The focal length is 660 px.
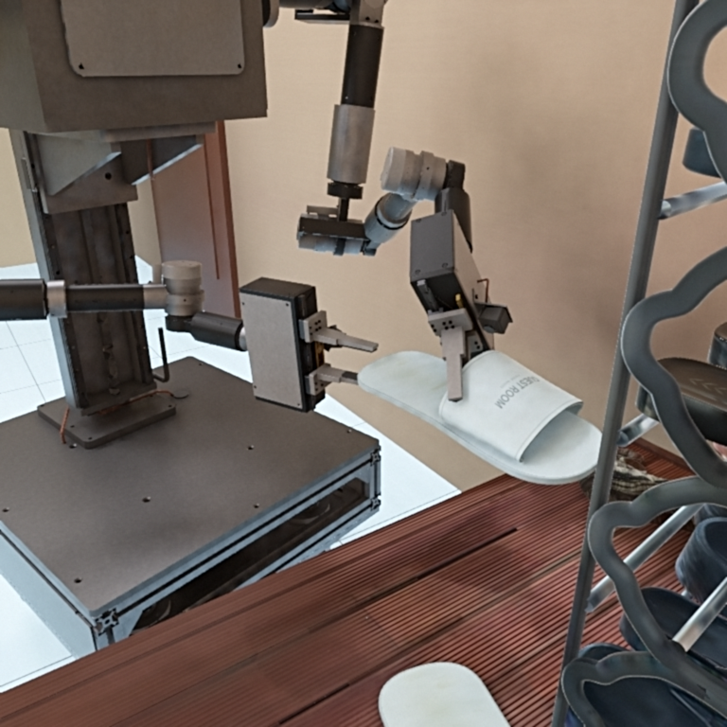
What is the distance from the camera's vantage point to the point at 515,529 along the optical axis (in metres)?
0.863

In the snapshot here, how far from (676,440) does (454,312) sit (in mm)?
290

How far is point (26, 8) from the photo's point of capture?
63.5 centimetres

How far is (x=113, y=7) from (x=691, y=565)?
82.0cm

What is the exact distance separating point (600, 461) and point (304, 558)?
0.681 m

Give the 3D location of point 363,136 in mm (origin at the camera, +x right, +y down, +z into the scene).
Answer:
(1, -357, 1041)

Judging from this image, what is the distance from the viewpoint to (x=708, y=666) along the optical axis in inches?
21.12

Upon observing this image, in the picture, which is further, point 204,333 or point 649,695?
point 204,333

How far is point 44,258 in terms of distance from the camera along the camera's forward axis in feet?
3.195

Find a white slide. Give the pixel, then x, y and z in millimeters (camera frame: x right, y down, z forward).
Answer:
(515, 416), at (136, 47, 591)

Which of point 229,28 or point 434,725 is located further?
point 229,28

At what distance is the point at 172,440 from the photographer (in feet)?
3.560

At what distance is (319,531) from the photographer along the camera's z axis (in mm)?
1025

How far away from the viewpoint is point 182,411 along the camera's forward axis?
46.37 inches

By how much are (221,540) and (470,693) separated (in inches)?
15.34

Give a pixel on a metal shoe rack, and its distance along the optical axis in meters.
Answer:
(691, 54), 0.310 meters

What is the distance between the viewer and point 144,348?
1.131 meters

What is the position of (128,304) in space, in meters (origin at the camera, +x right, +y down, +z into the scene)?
(-0.304, -0.076, 0.855)
